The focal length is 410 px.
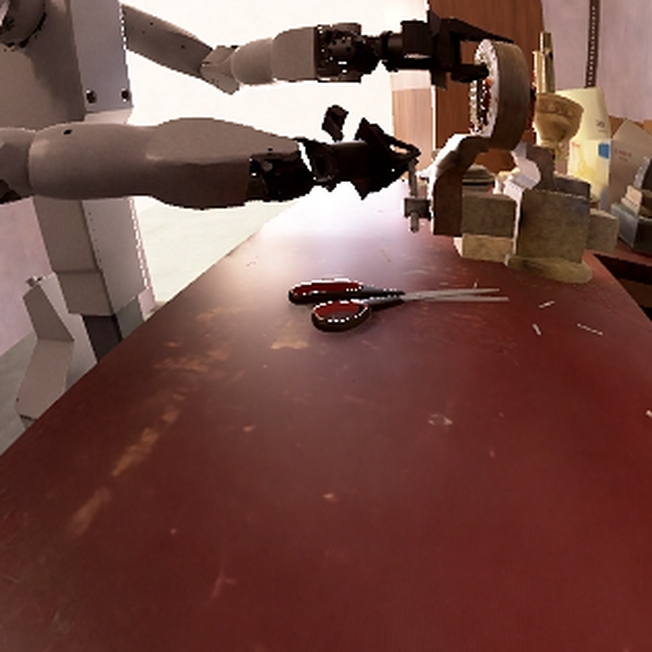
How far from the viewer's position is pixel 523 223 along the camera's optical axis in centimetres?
47.0

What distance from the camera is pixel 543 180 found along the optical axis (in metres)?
0.445

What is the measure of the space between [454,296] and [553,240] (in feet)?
0.636

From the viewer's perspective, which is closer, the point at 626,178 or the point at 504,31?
the point at 626,178

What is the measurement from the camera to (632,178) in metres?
0.689

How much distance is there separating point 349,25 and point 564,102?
0.419m

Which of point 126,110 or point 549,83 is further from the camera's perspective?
point 126,110

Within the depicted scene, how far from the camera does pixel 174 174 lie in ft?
1.403

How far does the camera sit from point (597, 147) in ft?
2.445

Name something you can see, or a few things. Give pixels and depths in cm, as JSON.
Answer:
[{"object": "bench vise", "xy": [543, 225], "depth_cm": 46.6}, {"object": "brown motor stator", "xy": [504, 110], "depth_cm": 39.4}, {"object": "electrical appliance", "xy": [638, 199], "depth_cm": 61.1}, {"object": "fan motor", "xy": [553, 122], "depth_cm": 62.4}]

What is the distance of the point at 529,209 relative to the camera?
0.460 metres

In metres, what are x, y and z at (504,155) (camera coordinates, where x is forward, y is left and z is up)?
(1.352, -0.675, 0.631)

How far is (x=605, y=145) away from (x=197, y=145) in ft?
2.716

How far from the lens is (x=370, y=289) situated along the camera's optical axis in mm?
404

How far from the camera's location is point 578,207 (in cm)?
44.5

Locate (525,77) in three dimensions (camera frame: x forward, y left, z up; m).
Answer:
(0.370, -0.232, 0.278)

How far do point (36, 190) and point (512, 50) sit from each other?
597 mm

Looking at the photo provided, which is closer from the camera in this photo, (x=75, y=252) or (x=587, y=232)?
(x=587, y=232)
